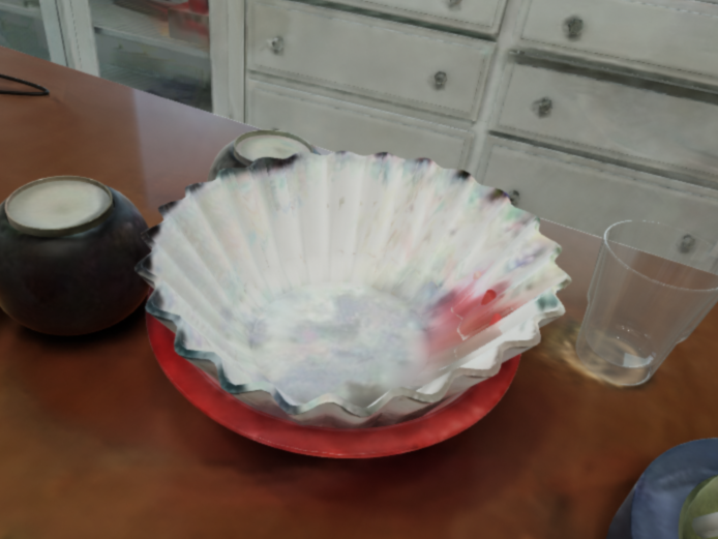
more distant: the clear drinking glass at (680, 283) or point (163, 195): point (163, 195)
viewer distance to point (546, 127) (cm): 143
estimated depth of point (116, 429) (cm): 22
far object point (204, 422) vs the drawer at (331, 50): drawer at (331, 50)
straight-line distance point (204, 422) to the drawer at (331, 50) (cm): 141
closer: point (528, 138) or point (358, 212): point (358, 212)
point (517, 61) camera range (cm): 137
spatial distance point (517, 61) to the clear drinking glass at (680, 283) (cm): 123
